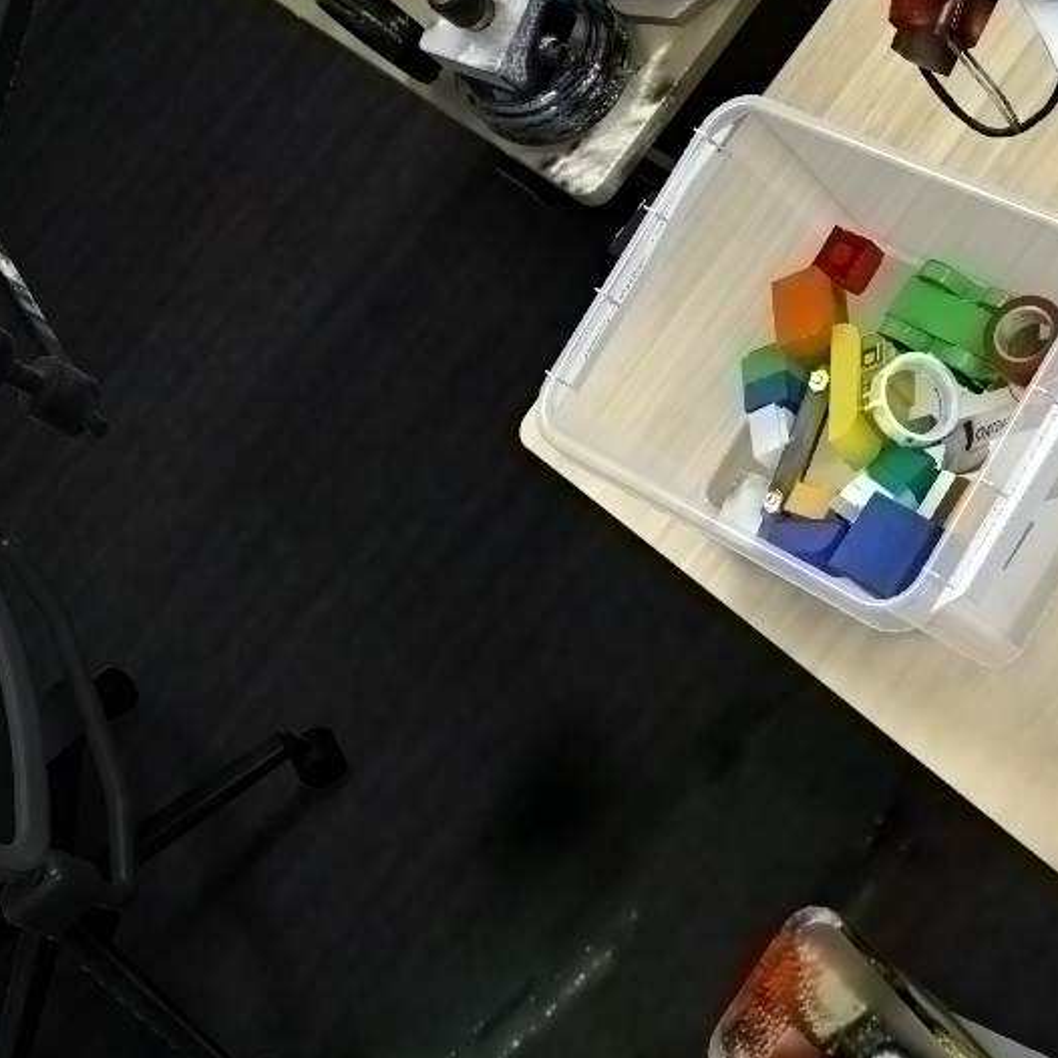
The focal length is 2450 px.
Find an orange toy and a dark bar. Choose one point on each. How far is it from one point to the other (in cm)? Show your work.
Orange toy: at (799, 334), depth ≈ 149.6 cm
Dark bar: at (799, 433), depth ≈ 148.7 cm
Offset across the image ≈ 6.1 cm
Depth offset = 149.6 − 148.7 = 0.9 cm
Total distance = √(offset across the image² + depth offset²) = √(6.1² + 0.9²) = 6.2 cm
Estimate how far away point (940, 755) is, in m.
1.390
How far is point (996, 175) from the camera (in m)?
1.524
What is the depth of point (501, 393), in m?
2.897
